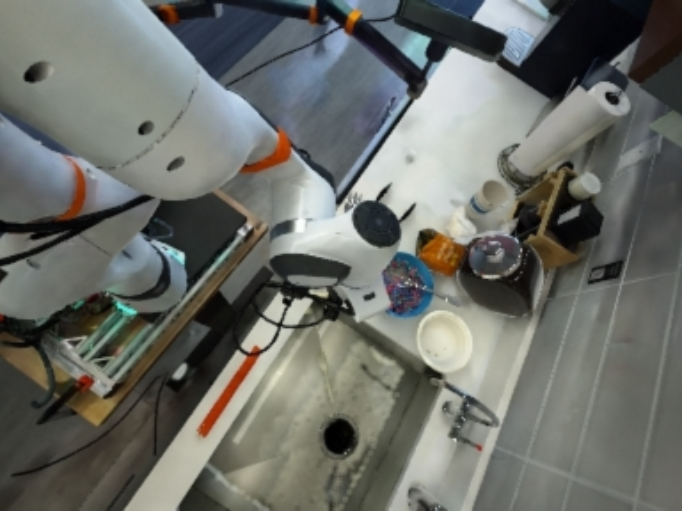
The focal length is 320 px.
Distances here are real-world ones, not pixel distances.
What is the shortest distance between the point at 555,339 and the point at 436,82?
0.935m

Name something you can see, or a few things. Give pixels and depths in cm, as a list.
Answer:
- white bowl (443, 350): 87.9 cm
- paper cup (489, 196): 99.8 cm

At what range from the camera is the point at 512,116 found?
1199mm

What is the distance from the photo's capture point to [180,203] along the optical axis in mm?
830

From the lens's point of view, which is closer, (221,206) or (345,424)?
(221,206)

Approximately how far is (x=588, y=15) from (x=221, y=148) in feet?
4.362

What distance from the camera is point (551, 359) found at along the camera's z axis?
2.401 ft

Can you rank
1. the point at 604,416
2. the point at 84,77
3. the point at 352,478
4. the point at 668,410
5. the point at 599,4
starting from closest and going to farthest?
the point at 84,77 → the point at 668,410 → the point at 604,416 → the point at 352,478 → the point at 599,4

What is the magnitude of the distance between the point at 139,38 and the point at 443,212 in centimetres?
93.4

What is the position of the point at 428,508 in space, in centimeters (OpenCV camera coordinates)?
(18.1, 52.3, 67.0)

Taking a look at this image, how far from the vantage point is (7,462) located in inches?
50.67

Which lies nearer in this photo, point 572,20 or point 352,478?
point 352,478

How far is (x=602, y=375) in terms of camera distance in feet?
1.966

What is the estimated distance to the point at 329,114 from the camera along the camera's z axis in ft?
6.898

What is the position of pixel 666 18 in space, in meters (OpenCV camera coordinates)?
(0.401, -0.292, 0.401)

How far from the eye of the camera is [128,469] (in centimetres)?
135.6

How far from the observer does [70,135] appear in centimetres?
19.6

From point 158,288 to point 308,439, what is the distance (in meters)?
0.587
